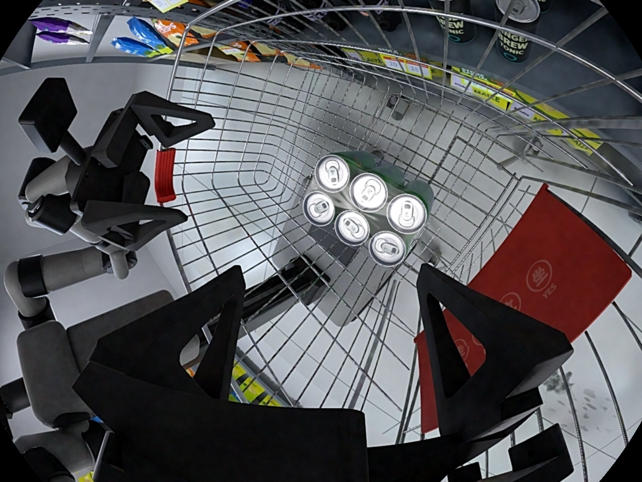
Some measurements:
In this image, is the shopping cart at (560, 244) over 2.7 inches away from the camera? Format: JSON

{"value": true}

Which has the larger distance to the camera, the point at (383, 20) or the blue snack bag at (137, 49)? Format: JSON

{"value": "blue snack bag at (137, 49)"}

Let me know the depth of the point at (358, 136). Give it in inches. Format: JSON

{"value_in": 37.6}

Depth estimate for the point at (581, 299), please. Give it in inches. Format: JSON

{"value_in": 4.6}

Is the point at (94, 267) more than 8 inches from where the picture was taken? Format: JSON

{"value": true}

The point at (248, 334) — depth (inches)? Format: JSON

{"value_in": 11.6}

